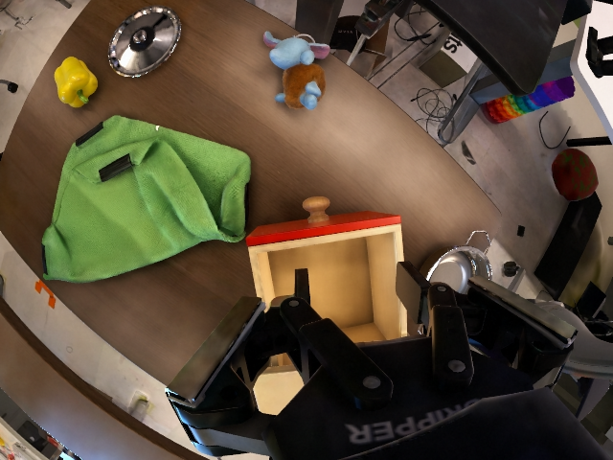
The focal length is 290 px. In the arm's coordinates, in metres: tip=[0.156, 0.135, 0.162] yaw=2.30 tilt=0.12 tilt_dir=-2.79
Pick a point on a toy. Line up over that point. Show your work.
Toy: pixel (299, 59)
Where the gripper would land: (324, 238)
Error right in the image ≈ -0.018 m
Error up in the image ≈ 0.177 m
Image right, in the arm's axes = (cos(yaw), sin(yaw)) = (cos(2.30), sin(2.30)) = (-0.666, 0.746)
Image up, in the arm's axes = (-sin(yaw), cos(yaw)) = (-0.746, -0.666)
Move = error right · image right + error up · image up = -0.018 · (-0.666, 0.746) + 0.177 · (-0.746, -0.666) = (-0.120, -0.131) m
New position = tip + move = (0.156, 0.135) + (-0.120, -0.131) = (0.036, 0.004) m
Length of the move = √((-0.120)² + (-0.131)²) = 0.178 m
Lined up to begin with (within 0.02 m)? 0.178 ≥ 0.02, so no
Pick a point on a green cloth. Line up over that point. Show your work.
Green cloth: pixel (133, 182)
Where the gripper would land: (324, 238)
Error right in the image ≈ -0.201 m
Error up in the image ≈ 0.072 m
Image right, in the arm's axes = (cos(yaw), sin(yaw)) = (cos(2.30), sin(2.30)) = (-0.666, 0.746)
Image up, in the arm's axes = (-sin(yaw), cos(yaw)) = (-0.746, -0.666)
Move = error right · image right + error up · image up = -0.201 · (-0.666, 0.746) + 0.072 · (-0.746, -0.666) = (0.080, -0.198) m
New position = tip + move = (0.156, 0.135) + (0.080, -0.198) = (0.236, -0.063) m
Length of the move = √(0.080² + (-0.198)²) = 0.214 m
Lined up to begin with (within 0.02 m)? 0.214 ≥ 0.02, so no
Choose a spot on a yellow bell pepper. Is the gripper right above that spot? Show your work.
Yellow bell pepper: pixel (79, 80)
Where the gripper would land: (324, 238)
Error right in the image ≈ -0.255 m
Error up in the image ≈ 0.192 m
Image right, in the arm's axes = (cos(yaw), sin(yaw)) = (cos(2.30), sin(2.30)) = (-0.666, 0.746)
Image up, in the arm's axes = (-sin(yaw), cos(yaw)) = (-0.746, -0.666)
Move = error right · image right + error up · image up = -0.255 · (-0.666, 0.746) + 0.192 · (-0.746, -0.666) = (0.027, -0.318) m
New position = tip + move = (0.156, 0.135) + (0.027, -0.318) = (0.183, -0.183) m
Length of the move = √(0.027² + (-0.318)²) = 0.319 m
Lined up (within 0.02 m)? 0.319 ≥ 0.02, so no
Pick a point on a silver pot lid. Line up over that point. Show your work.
Silver pot lid: pixel (145, 33)
Where the gripper would land: (324, 238)
Error right in the image ≈ -0.187 m
Error up in the image ≈ 0.245 m
Image right, in the arm's axes = (cos(yaw), sin(yaw)) = (cos(2.30), sin(2.30)) = (-0.666, 0.746)
Image up, in the arm's axes = (-sin(yaw), cos(yaw)) = (-0.746, -0.666)
Move = error right · image right + error up · image up = -0.187 · (-0.666, 0.746) + 0.245 · (-0.746, -0.666) = (-0.058, -0.303) m
New position = tip + move = (0.156, 0.135) + (-0.058, -0.303) = (0.098, -0.168) m
Length of the move = √((-0.058)² + (-0.303)²) = 0.309 m
Lined up to begin with (within 0.02 m)? 0.309 ≥ 0.02, so no
